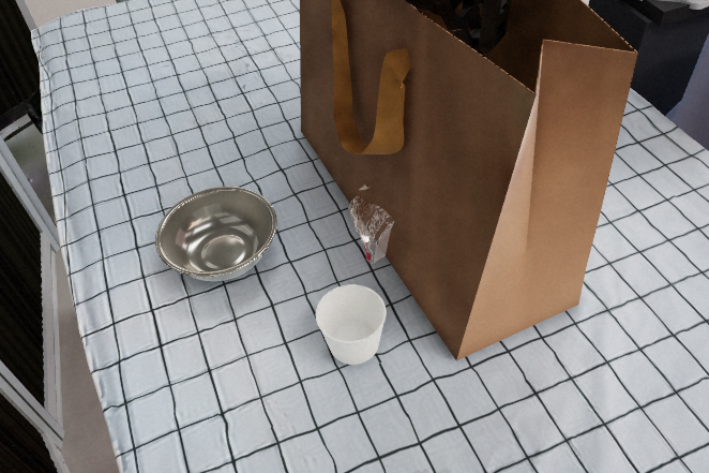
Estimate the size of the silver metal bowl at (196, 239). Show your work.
Real size ≈ 12.9 cm
Opposite edges: (156, 233), (276, 233)
Size in the image = 276 - 156 = 120 px
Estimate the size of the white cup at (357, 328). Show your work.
Real size ≈ 7.2 cm
Opposite edges: (338, 287), (371, 357)
Size in the image = √((371 - 338)² + (357 - 287)²) = 77 px
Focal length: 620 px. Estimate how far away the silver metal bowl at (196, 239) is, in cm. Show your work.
Depth = focal length × real size / size in the image = 620 × 12.9 / 120 = 66.7 cm
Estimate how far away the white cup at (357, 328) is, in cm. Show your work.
Depth = focal length × real size / size in the image = 620 × 7.2 / 77 = 58.0 cm
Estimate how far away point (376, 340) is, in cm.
55.9
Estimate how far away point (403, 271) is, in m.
0.632
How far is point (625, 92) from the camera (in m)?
0.415
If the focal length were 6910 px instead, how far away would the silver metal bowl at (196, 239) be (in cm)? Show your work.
Depth = focal length × real size / size in the image = 6910 × 12.9 / 120 = 742.8 cm
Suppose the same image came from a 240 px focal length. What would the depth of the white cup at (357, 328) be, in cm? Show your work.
Depth = focal length × real size / size in the image = 240 × 7.2 / 77 = 22.4 cm
